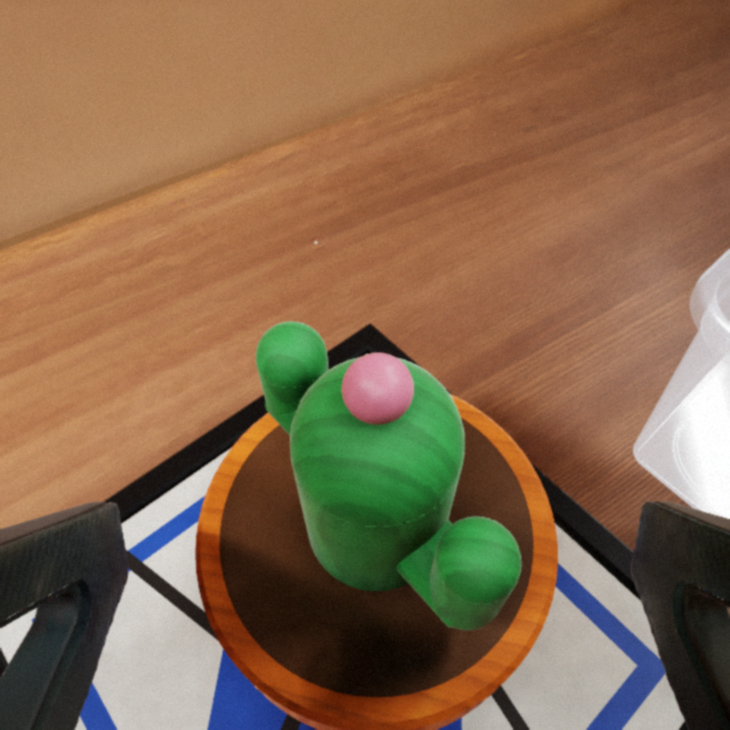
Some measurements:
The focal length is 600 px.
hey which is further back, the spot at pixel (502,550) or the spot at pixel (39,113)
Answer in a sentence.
The spot at pixel (39,113) is more distant.

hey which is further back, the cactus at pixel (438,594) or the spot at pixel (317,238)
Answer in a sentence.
The spot at pixel (317,238) is more distant.

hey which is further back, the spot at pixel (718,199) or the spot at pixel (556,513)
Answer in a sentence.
The spot at pixel (718,199) is more distant.

